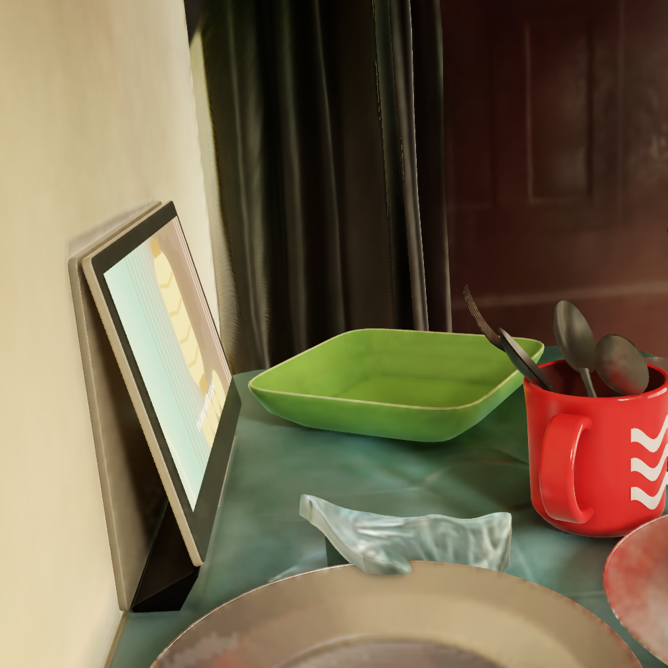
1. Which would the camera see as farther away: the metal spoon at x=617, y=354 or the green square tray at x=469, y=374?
the green square tray
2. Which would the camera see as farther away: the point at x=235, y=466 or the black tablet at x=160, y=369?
the point at x=235, y=466
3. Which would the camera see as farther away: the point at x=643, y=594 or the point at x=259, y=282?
the point at x=259, y=282
